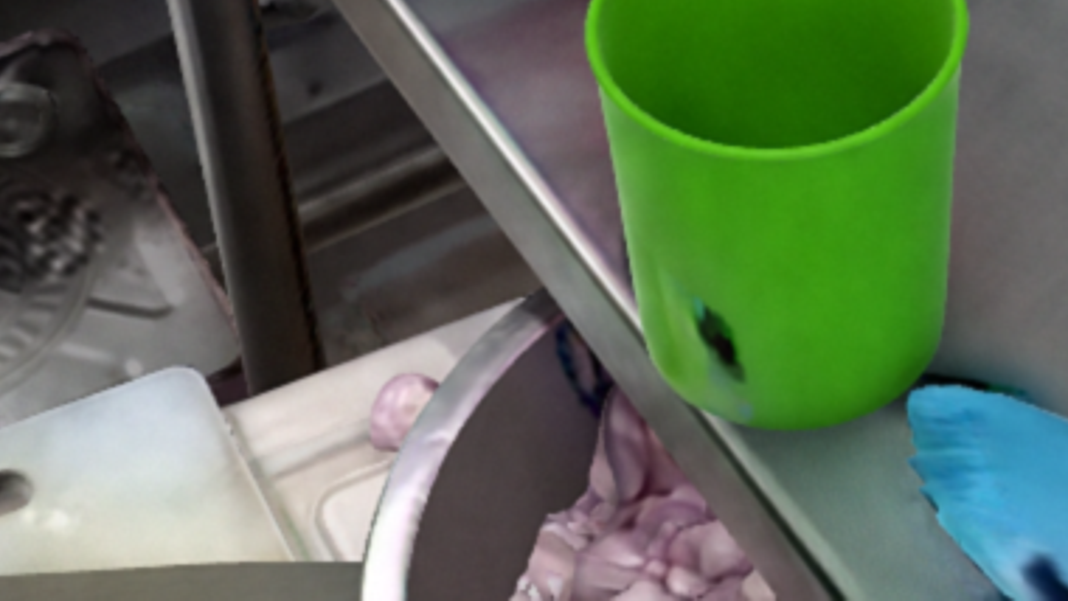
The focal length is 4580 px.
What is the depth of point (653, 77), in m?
1.231
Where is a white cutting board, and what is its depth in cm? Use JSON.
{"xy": [127, 506], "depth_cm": 147.0}
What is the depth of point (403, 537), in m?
1.304
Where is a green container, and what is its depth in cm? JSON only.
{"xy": [822, 318], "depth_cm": 119.3}
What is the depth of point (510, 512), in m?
1.344
